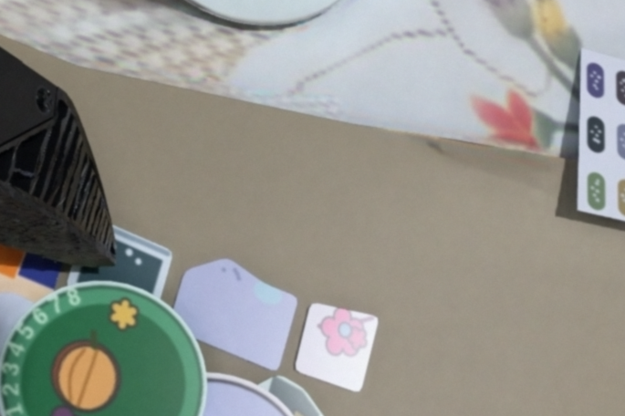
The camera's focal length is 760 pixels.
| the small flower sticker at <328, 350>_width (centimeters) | 2 |
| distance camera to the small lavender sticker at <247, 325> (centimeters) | 22 |
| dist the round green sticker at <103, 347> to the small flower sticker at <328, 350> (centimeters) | 6 |
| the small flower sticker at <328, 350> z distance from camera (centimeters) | 22 |
